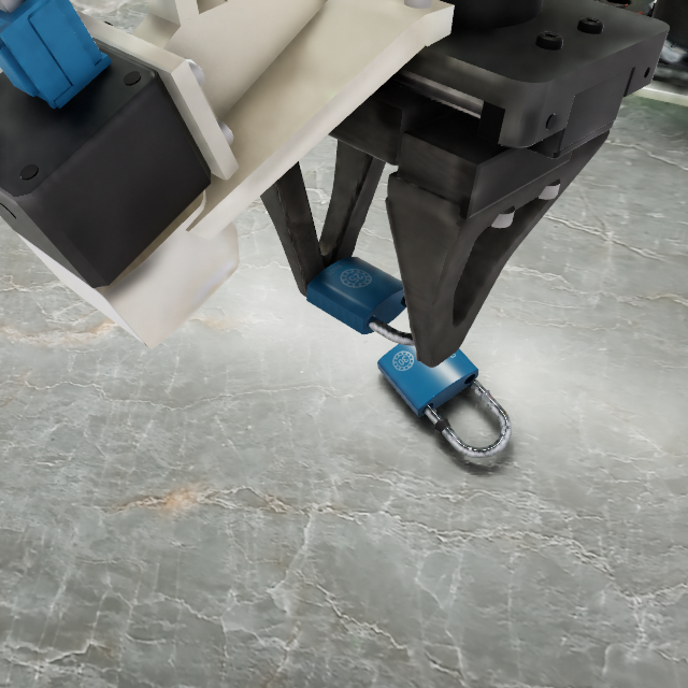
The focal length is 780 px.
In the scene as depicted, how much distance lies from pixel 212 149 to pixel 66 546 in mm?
279

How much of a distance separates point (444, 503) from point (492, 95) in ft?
0.801

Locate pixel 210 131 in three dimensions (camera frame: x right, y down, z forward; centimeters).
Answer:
(-2.3, -3.7, 13.5)

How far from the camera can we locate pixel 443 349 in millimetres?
232

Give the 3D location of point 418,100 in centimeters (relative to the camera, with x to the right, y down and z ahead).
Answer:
(1.6, -5.3, 16.8)

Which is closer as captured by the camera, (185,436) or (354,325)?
(354,325)

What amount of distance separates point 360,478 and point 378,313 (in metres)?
0.147

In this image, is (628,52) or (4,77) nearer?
(4,77)

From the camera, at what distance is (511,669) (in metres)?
0.321

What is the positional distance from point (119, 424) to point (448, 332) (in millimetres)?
224

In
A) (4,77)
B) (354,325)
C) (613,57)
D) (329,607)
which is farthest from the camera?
(329,607)

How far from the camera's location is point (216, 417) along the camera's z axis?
39.1 centimetres

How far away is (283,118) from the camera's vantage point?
14.7 cm

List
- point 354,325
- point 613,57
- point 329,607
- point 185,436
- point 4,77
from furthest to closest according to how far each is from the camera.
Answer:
point 185,436
point 329,607
point 354,325
point 613,57
point 4,77

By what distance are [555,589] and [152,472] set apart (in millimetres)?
195

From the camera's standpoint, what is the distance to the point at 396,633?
0.331 metres

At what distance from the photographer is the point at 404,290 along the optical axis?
20.8 cm

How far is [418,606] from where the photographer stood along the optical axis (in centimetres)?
33.7

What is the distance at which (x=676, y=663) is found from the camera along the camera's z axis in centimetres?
31.8

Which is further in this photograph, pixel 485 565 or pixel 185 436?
pixel 185 436

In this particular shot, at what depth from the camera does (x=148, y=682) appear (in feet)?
1.076

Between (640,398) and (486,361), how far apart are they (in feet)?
0.251

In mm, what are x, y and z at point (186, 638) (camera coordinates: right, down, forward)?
(-68, 127, 336)
